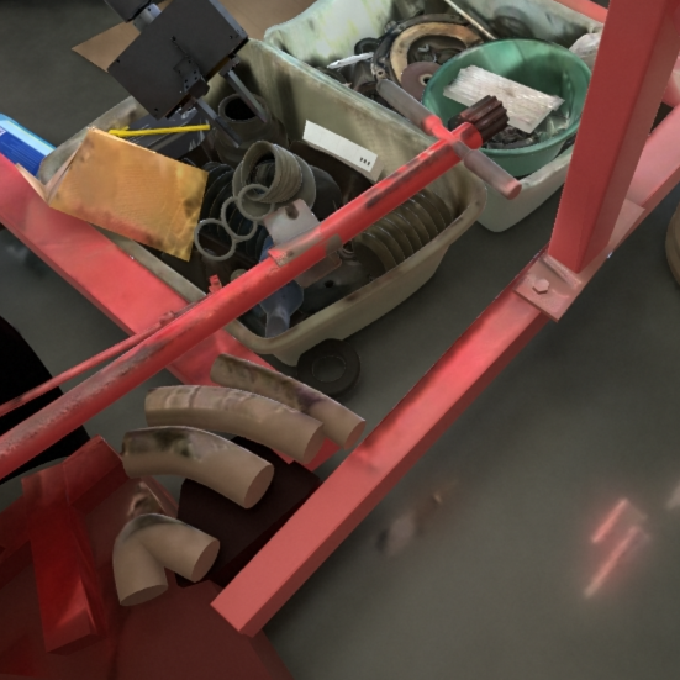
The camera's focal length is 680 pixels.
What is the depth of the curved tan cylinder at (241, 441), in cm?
72.5
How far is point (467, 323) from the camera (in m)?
1.029
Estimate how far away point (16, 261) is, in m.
1.091
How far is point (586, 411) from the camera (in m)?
0.957
